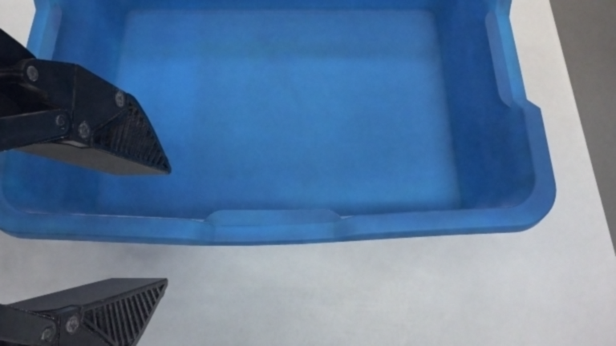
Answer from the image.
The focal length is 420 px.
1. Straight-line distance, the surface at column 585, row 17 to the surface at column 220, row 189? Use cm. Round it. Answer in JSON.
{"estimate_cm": 148}
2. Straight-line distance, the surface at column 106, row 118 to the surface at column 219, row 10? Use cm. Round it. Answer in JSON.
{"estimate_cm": 25}
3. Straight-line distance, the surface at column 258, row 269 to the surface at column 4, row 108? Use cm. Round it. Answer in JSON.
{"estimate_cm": 20}
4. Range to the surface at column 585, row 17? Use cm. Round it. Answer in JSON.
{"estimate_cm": 133}
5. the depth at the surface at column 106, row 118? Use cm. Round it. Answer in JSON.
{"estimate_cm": 14}
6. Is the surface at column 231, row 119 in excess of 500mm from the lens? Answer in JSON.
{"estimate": false}
